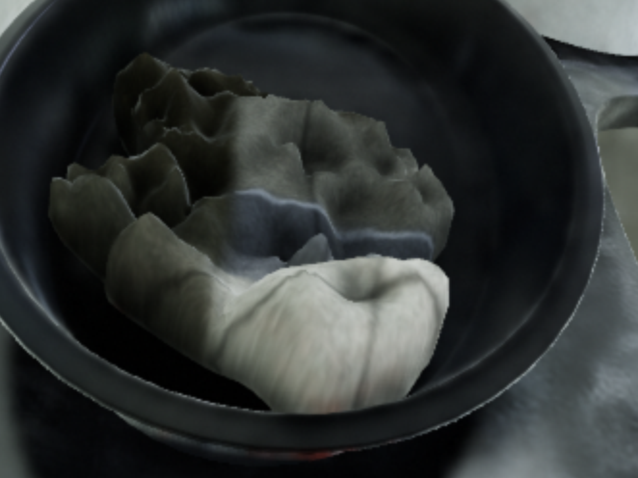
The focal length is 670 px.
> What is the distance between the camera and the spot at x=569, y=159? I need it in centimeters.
Roughly 15.0cm.
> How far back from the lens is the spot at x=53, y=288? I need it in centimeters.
Roughly 12.6cm.
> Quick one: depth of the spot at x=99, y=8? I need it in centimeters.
Roughly 18.7cm.
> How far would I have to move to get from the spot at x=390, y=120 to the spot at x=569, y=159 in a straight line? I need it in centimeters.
Roughly 7.4cm.
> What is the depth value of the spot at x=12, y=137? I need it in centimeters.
Roughly 13.0cm.
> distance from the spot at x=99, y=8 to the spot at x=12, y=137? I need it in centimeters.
Roughly 7.5cm.
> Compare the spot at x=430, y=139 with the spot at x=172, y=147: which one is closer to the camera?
The spot at x=172, y=147.
